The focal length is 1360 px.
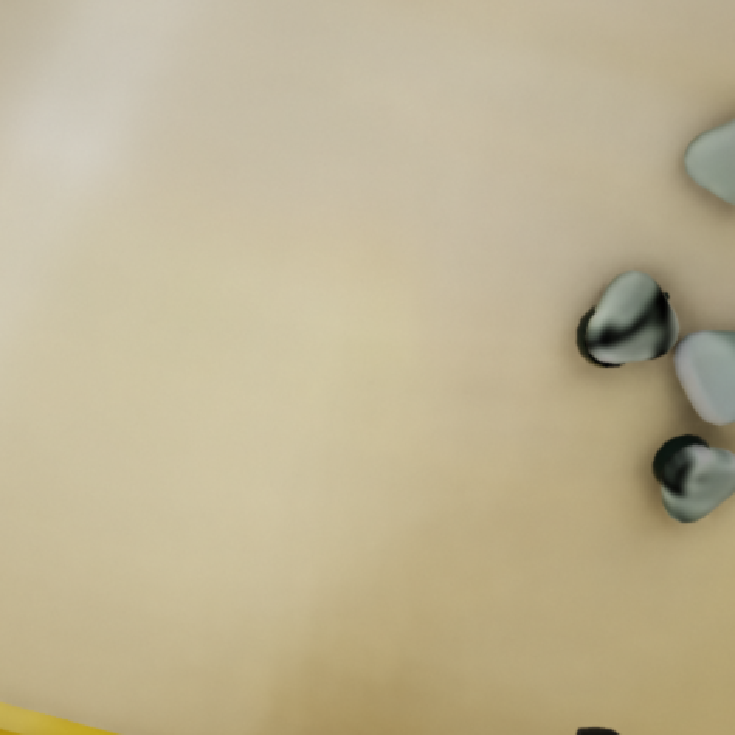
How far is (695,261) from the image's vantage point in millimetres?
162

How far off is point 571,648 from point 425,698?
0.80 inches

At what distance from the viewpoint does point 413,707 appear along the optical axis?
184mm

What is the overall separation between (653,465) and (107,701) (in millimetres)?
78

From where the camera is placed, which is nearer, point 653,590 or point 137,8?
point 137,8

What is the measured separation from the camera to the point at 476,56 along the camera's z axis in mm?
152

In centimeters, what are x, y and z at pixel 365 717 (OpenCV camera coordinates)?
(0.0, 4.7, 18.5)

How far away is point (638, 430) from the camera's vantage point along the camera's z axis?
170 millimetres

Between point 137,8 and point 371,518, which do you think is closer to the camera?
point 137,8

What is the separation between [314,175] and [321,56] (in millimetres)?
14

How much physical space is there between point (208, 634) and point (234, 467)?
2.4cm

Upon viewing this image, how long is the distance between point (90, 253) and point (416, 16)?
0.155 feet

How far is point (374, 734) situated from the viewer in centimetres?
18.6

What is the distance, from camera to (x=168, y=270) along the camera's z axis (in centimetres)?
16.1

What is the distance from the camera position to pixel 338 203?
0.520 ft

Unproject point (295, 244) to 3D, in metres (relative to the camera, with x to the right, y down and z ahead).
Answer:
(-0.009, -0.015, 0.160)

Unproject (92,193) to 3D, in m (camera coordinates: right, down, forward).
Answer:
(-0.032, -0.020, 0.157)

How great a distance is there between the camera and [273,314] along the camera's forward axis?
0.163m

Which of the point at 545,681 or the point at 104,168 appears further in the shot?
the point at 545,681

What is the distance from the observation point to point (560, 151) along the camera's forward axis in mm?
156
